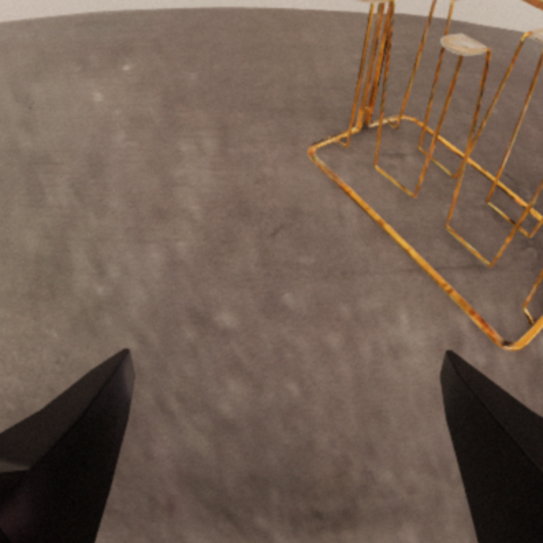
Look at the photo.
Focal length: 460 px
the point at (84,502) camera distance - 9.2 centimetres
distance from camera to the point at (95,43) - 49.6 centimetres
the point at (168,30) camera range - 52.1 centimetres
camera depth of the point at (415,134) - 39.2 centimetres
